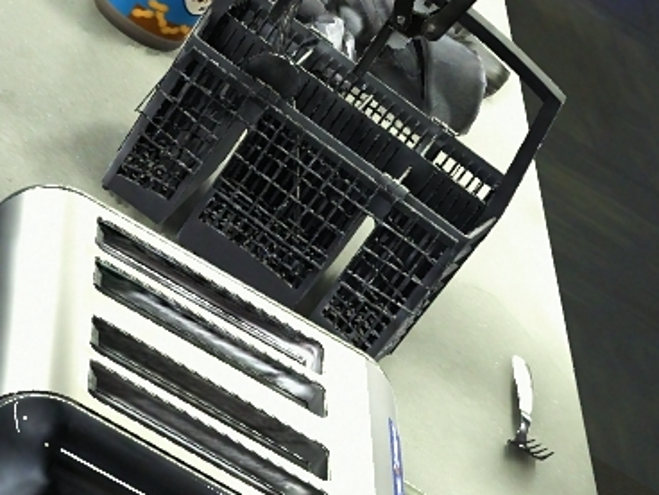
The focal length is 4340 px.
From the camera's viewpoint, the closer of the spot at pixel (x=171, y=460) and the silver fork at (x=527, y=384) is the spot at pixel (x=171, y=460).
From the camera's viewpoint, the closer of the gray basket at (x=425, y=198) and the spot at pixel (x=110, y=399) is the spot at pixel (x=110, y=399).
Of the spot at pixel (x=185, y=291) and the spot at pixel (x=188, y=162), the more remote from the camera is the spot at pixel (x=188, y=162).
The estimated depth of the spot at pixel (x=97, y=364) from the camera is 6.8ft.
The spot at pixel (x=208, y=104) appears at a camera distance of 8.9ft.
The silver fork at (x=527, y=384) and the spot at pixel (x=110, y=399) sit about 2.8ft from each other.
